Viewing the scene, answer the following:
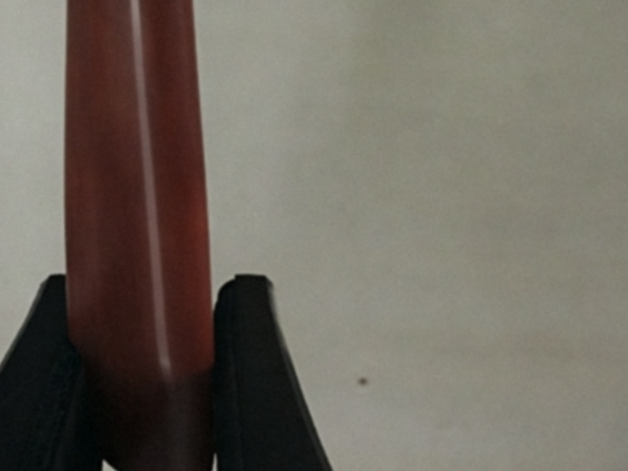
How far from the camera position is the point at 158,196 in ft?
0.305

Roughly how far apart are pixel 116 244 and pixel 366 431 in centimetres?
13.9

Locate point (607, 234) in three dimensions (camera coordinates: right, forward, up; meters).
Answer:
(0.057, 0.203, 0.000)

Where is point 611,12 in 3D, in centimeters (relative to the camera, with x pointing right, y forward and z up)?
(5.2, 18.3, 3.9)

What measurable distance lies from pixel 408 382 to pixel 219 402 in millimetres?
124

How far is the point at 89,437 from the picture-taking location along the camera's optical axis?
11.2 centimetres

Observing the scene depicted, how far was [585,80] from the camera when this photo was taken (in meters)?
0.189

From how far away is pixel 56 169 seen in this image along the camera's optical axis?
19.8 cm

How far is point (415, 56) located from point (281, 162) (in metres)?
0.032

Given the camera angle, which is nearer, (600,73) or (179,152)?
(179,152)

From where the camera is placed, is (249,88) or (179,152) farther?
(249,88)

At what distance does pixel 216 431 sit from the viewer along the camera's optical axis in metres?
0.097

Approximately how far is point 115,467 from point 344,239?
95 mm

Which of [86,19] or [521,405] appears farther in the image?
[521,405]

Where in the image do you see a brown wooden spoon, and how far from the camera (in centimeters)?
(135, 176), 9.2 centimeters

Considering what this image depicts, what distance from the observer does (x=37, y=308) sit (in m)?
0.110

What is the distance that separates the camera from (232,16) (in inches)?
7.25

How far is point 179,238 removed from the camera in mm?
95
